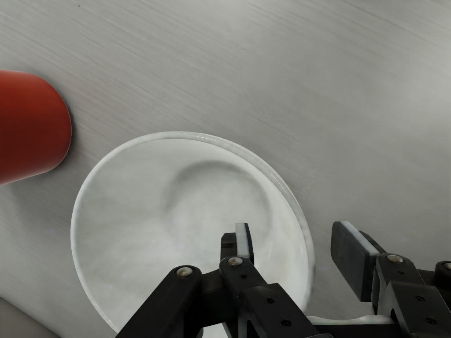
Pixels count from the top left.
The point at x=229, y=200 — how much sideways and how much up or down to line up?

left 2.9cm; up 0.0cm

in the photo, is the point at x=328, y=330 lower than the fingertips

yep

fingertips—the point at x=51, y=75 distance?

about 21.2cm

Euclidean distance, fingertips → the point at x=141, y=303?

about 10.3cm

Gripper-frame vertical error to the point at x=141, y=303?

down 5.5cm

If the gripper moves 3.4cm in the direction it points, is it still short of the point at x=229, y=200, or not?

yep

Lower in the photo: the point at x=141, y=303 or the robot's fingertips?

the point at x=141, y=303

